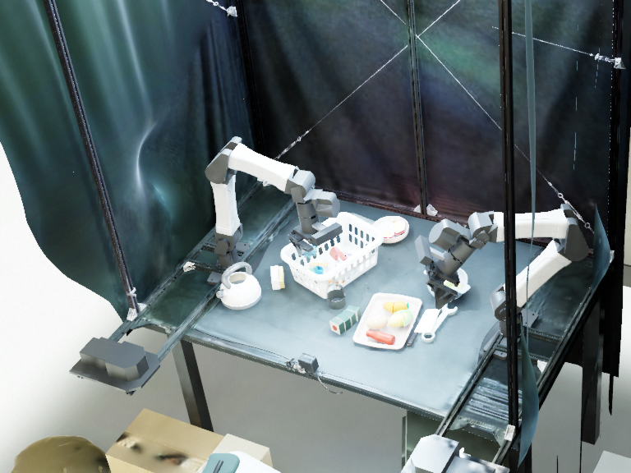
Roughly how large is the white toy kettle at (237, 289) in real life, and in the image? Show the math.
True size ≈ 13.5 cm
Opposite edges: (227, 268), (246, 308)
Size in the image = √((246 - 227)² + (308 - 268)²) = 44 px
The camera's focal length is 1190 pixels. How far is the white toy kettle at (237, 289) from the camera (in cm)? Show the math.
Depth = focal length · true size / size in the image = 1190 · 13.5 / 44 = 365.1 cm
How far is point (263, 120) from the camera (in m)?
3.890
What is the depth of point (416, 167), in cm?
368.2
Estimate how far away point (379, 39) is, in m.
3.457
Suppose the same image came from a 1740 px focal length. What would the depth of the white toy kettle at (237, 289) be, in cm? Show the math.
Depth = focal length · true size / size in the image = 1740 · 13.5 / 44 = 533.9 cm
